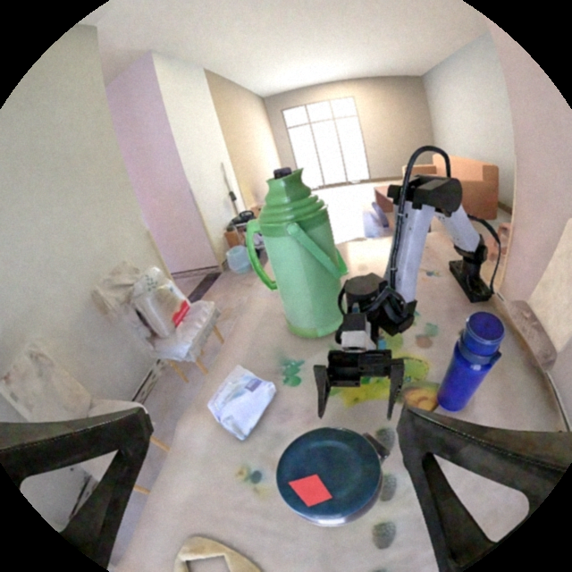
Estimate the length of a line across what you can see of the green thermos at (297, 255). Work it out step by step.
Real span ~ 20.0 cm
Endpoints: (254, 270), (335, 244)
Span in the image = sqrt((335 - 254)**2 + (270 - 244)**2) = 85 px
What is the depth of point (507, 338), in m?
0.36
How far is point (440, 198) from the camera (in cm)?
29.8
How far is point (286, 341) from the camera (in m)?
0.57
